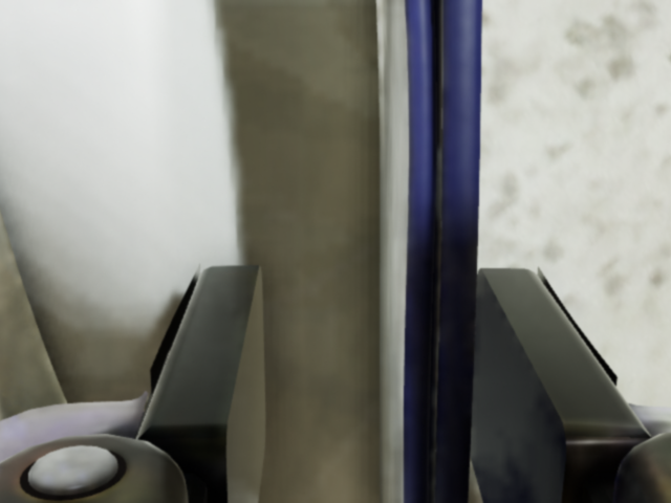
Estimate the distance between the camera and the point at (228, 288). Tell me briefly.
Answer: 8.4 cm from the camera.
Which is closest to the camera between the point at (545, 266) and the point at (249, 50)? Tell me briefly.
Answer: That would be the point at (249, 50).
How long would a straight line from the point at (50, 293) to the point at (55, 319) be? Tell me briefly.
Answer: roughly 0.3 cm
What's the distance to the point at (112, 187) from the camera position? Tell me briefly.
Answer: It's about 10.3 cm away.
What's the length of the vector from the point at (228, 288) to the point at (249, 50)? Tell me briefly.
Answer: Around 3.4 cm.
Give the depth of the point at (55, 319) relative to the camera. Tell me briefly.
Answer: That's 10.5 cm.
